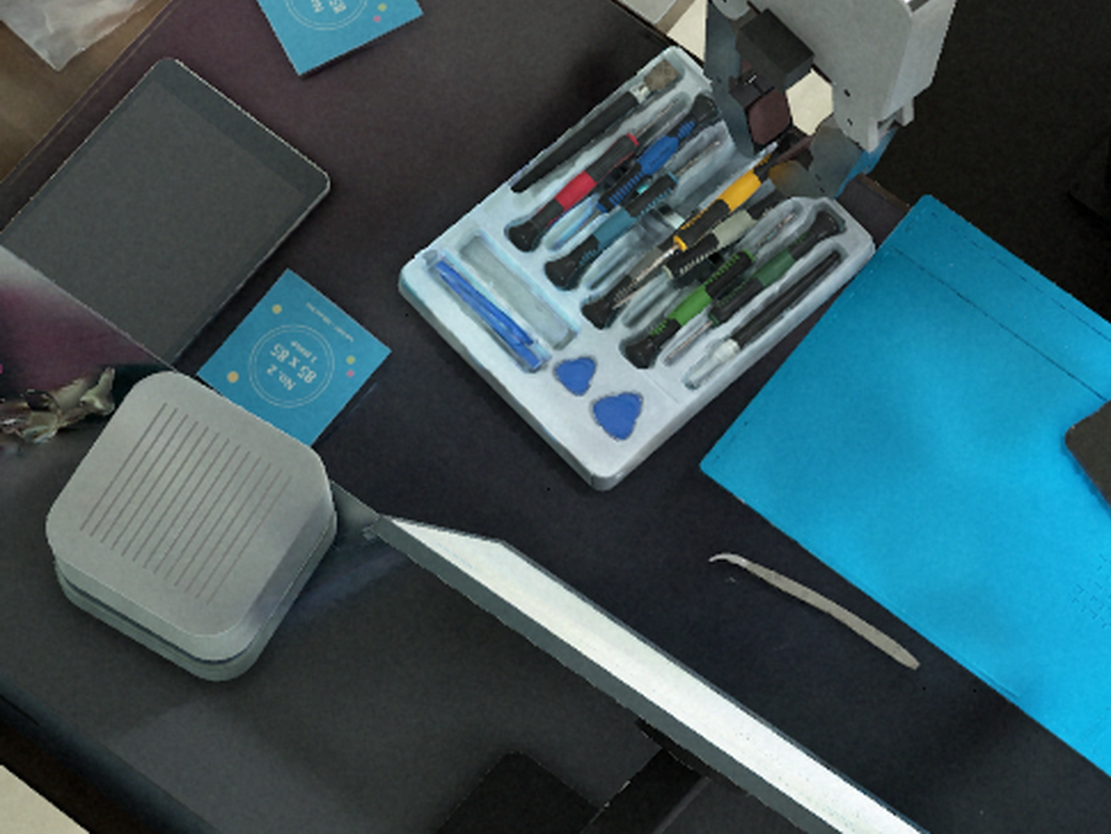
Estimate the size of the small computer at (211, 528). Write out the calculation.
True size ~ 13.3 cm
Endpoints: (89, 450), (290, 580)
Size in the image = sqrt((290 - 89)**2 + (580 - 450)**2) = 239 px
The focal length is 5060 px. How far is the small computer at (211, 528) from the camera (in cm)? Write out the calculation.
Distance = focal length * true size / size in the image = 5060 * 13.3 / 239 = 281.6 cm
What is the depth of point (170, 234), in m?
3.12
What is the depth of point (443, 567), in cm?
273.6
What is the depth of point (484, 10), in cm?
318.1
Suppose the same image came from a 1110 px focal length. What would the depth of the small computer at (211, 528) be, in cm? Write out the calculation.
Distance = focal length * true size / size in the image = 1110 * 13.3 / 239 = 61.8 cm
